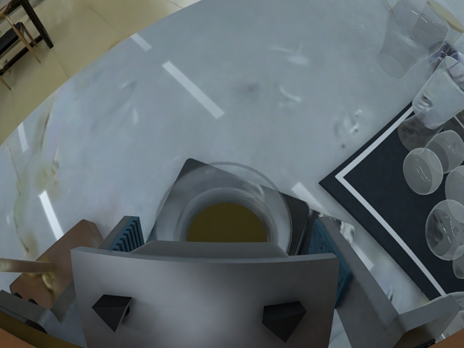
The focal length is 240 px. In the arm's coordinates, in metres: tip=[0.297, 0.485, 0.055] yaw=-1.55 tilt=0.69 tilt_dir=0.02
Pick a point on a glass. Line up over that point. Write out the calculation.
Glass: at (428, 164)
Where the gripper would land: (227, 246)
Offset right in the image ≈ 0.242 m
Offset up in the image ≈ 0.078 m
Image right, in the arm's axes = (cos(yaw), sin(yaw)) = (cos(-1.55), sin(-1.55)) = (0.021, -1.000)
Image up, in the arm's axes = (-sin(yaw), cos(yaw)) = (1.000, 0.021)
Move = offset right × image right + offset up × image up = 0.242 × (0.021, -1.000) + 0.078 × (1.000, 0.021) = (0.083, -0.240) m
New position = tip + move = (0.297, 0.485) + (0.083, -0.240) = (0.380, 0.245) m
Distance to move = √(0.083² + (-0.240)²) = 0.254 m
Lined up before the move (within 0.02 m)? 0.254 ≥ 0.02, so no
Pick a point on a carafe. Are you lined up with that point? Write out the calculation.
Carafe: at (405, 47)
Where the gripper would land: (227, 246)
Offset right in the image ≈ 0.252 m
Offset up in the image ≈ 0.247 m
Image right, in the arm's axes = (cos(yaw), sin(yaw)) = (cos(-1.55), sin(-1.55)) = (0.021, -1.000)
Image up, in the arm's axes = (-sin(yaw), cos(yaw)) = (1.000, 0.021)
Move = offset right × image right + offset up × image up = 0.252 × (0.021, -1.000) + 0.247 × (1.000, 0.021) = (0.252, -0.247) m
New position = tip + move = (0.297, 0.485) + (0.252, -0.247) = (0.549, 0.238) m
Distance to move = √(0.252² + (-0.247)²) = 0.353 m
Lined up (within 0.02 m)? 0.353 ≥ 0.02, so no
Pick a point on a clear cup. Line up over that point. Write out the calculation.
Clear cup: at (415, 137)
Where the gripper would land: (227, 246)
Offset right in the image ≈ 0.238 m
Offset up in the image ≈ 0.118 m
Image right, in the arm's axes = (cos(yaw), sin(yaw)) = (cos(-1.55), sin(-1.55)) = (0.021, -1.000)
Image up, in the arm's axes = (-sin(yaw), cos(yaw)) = (1.000, 0.021)
Move = offset right × image right + offset up × image up = 0.238 × (0.021, -1.000) + 0.118 × (1.000, 0.021) = (0.123, -0.236) m
New position = tip + move = (0.297, 0.485) + (0.123, -0.236) = (0.420, 0.249) m
Distance to move = √(0.123² + (-0.236)²) = 0.266 m
Lined up before the move (within 0.02 m)? 0.266 ≥ 0.02, so no
